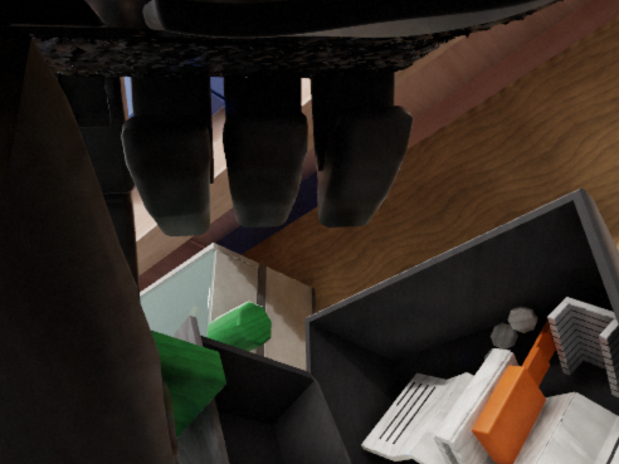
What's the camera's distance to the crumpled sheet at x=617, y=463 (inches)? 7.5 in.
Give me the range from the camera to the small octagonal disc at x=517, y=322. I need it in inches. 9.6 in.
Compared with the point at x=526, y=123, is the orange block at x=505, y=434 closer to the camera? Yes.
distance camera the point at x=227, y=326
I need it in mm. 269 mm.
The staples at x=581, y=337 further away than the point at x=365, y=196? Yes.
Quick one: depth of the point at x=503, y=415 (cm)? 20.1 cm.
